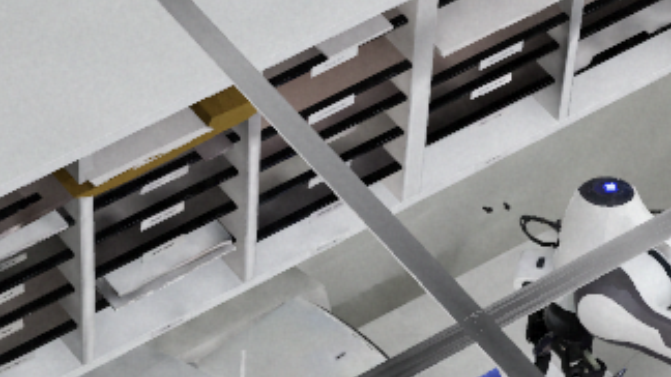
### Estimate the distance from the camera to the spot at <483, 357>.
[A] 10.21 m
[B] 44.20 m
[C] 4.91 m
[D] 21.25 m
C

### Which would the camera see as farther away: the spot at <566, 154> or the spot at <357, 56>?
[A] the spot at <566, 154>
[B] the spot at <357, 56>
A

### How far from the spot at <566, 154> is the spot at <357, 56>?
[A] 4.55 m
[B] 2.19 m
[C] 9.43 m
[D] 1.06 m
D

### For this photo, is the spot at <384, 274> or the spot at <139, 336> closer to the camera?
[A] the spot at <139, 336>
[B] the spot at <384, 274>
A

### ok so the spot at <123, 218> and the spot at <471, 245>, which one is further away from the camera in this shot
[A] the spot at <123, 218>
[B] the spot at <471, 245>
B

